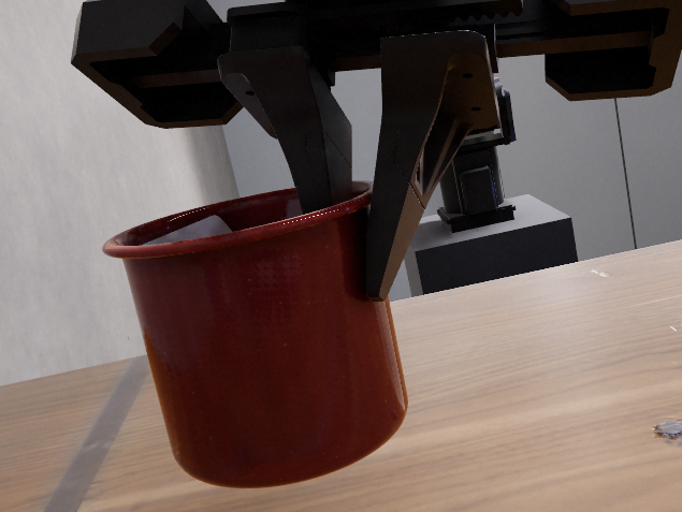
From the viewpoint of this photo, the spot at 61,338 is 1038 millimetres away.
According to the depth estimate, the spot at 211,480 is 248 millimetres from the camera.
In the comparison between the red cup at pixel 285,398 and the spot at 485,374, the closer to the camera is the red cup at pixel 285,398.
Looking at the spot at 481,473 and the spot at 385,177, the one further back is the spot at 481,473.
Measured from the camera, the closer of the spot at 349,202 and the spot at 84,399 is the spot at 349,202.
